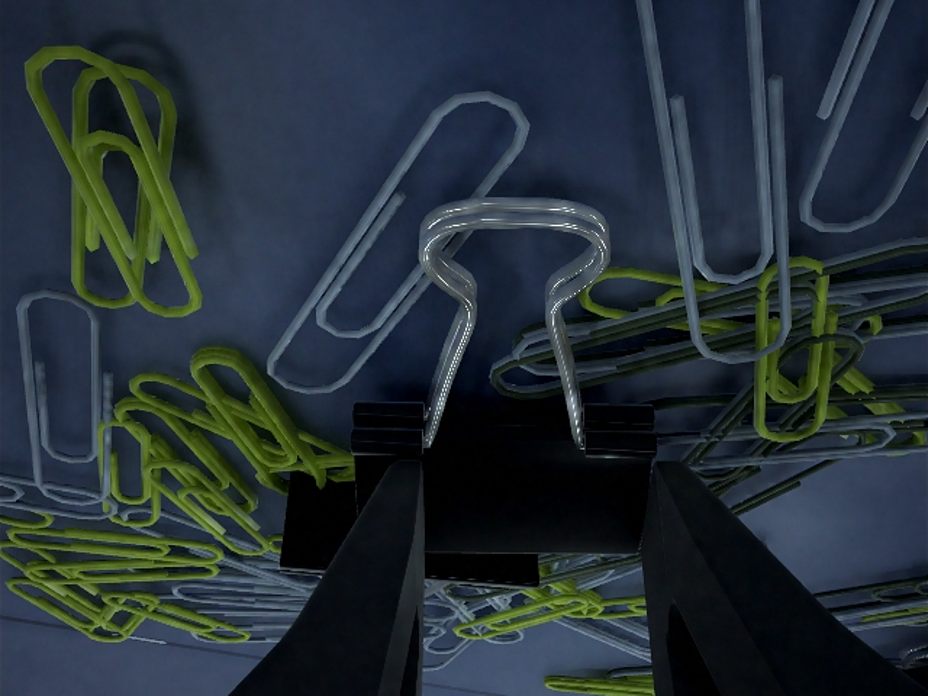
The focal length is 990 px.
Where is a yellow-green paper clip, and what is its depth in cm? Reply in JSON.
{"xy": [152, 543], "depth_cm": 14.1}
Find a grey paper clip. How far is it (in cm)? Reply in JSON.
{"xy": [666, 151], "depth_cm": 7.6}
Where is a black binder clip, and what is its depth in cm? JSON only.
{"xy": [570, 489], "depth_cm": 10.8}
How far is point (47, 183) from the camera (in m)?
0.08
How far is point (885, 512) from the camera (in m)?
0.14
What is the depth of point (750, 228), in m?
0.09
